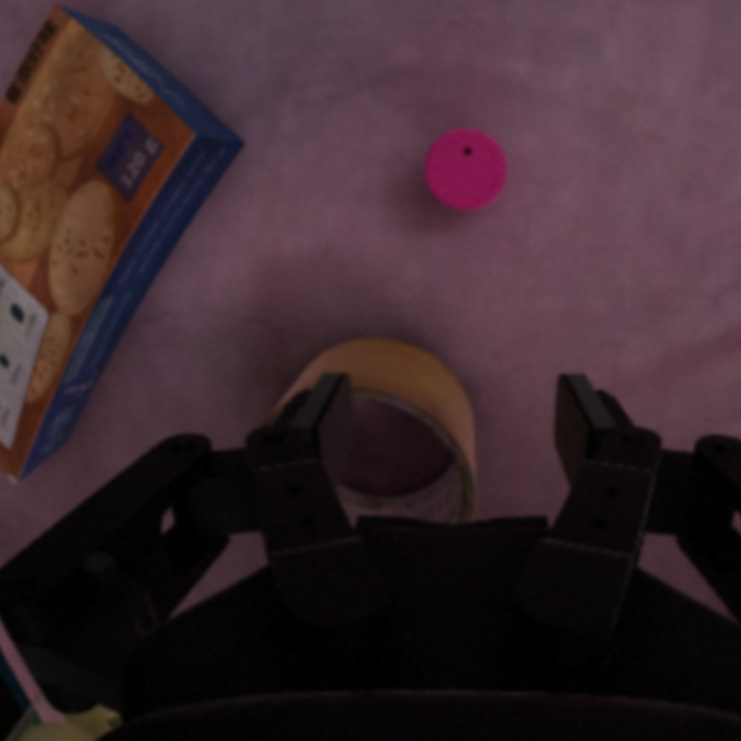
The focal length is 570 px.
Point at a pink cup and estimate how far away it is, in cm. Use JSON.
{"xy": [458, 159], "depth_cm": 18.3}
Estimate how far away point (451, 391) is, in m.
0.226
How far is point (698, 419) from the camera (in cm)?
25.3
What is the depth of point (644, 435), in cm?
10.9
